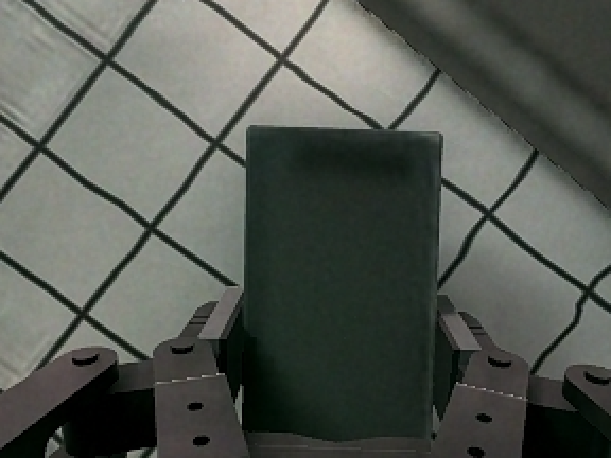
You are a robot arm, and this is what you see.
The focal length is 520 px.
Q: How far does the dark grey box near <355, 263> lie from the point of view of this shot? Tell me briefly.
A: It's 5.2 in away.
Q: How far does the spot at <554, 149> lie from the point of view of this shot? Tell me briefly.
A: It's 7.5 in away.
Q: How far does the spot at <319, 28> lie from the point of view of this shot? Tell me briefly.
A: It's 7.6 in away.
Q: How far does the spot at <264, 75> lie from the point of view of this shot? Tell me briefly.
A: It's 7.6 in away.
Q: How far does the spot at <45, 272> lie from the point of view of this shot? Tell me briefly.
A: It's 7.4 in away.
